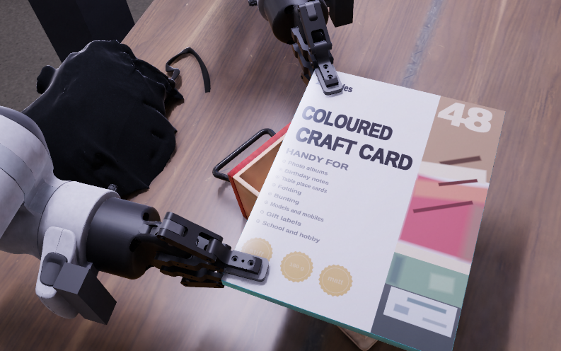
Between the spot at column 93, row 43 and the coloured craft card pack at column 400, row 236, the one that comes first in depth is the coloured craft card pack at column 400, row 236.
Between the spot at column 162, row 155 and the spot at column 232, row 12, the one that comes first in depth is the spot at column 162, row 155.
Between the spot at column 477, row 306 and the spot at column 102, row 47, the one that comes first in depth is the spot at column 477, row 306.
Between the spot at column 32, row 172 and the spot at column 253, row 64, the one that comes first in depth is the spot at column 32, row 172.
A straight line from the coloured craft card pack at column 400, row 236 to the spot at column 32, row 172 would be 0.35 m long.
